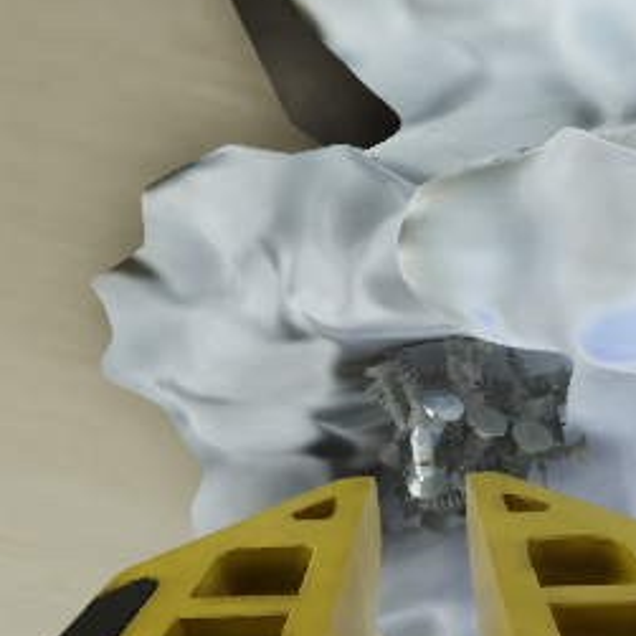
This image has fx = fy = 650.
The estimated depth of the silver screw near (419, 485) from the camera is 11.0 cm.
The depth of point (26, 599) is 18.0 cm.
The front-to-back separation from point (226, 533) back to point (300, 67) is 2.9 cm.
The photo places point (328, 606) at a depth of 6.2 cm.
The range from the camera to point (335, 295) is 8.9 cm.
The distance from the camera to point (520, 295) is 6.6 cm.
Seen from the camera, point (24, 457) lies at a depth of 15.8 cm.
